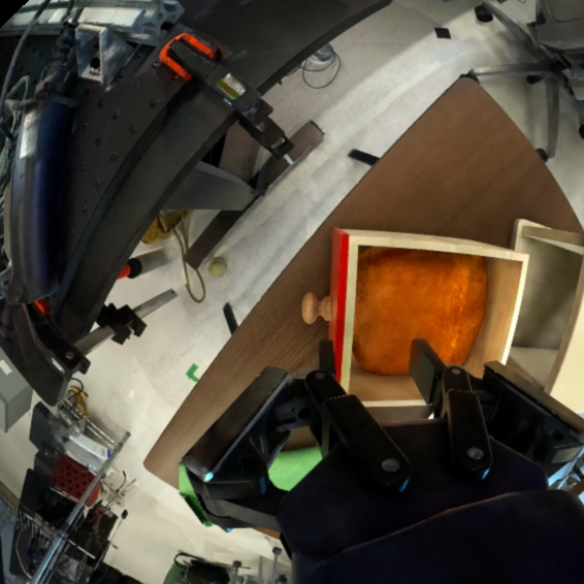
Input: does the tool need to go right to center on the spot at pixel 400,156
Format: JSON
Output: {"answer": true}
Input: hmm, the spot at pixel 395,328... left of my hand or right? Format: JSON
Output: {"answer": "right"}
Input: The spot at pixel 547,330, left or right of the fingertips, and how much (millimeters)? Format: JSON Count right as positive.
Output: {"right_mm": 227}
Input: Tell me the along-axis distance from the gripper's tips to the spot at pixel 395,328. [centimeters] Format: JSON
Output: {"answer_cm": 3.6}
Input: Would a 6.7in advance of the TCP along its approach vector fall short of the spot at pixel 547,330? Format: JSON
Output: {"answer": false}
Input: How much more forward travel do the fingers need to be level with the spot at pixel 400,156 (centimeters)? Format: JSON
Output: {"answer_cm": 10.1}
